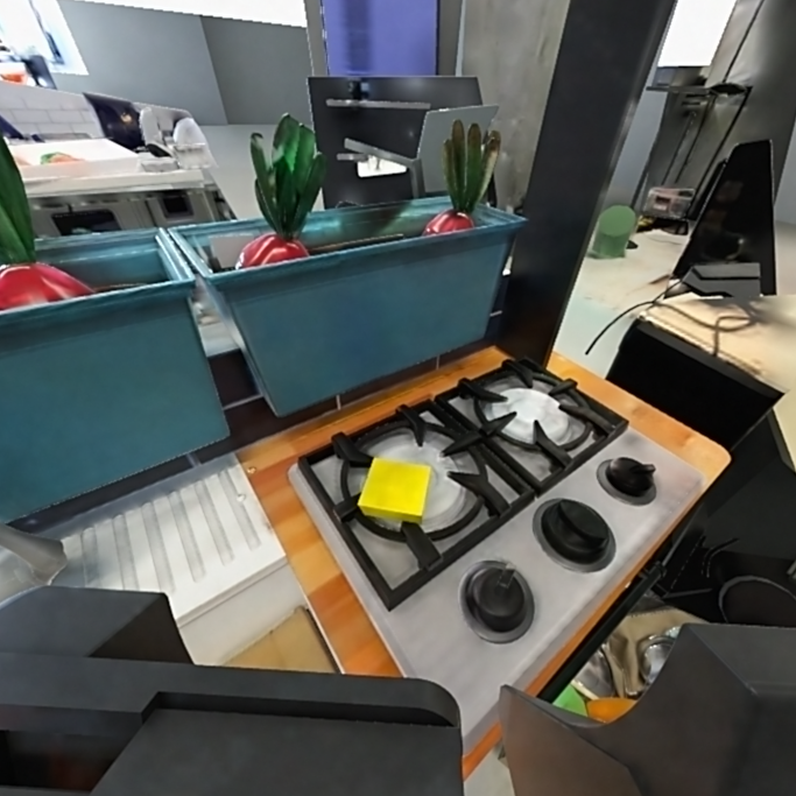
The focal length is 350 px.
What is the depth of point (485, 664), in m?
0.200
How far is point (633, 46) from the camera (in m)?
0.254
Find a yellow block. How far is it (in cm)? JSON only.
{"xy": [404, 486], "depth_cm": 23.0}
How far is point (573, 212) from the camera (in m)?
0.329
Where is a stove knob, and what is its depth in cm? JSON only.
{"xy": [487, 586], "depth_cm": 21.5}
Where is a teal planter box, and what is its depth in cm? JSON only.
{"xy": [402, 309], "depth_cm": 29.2}
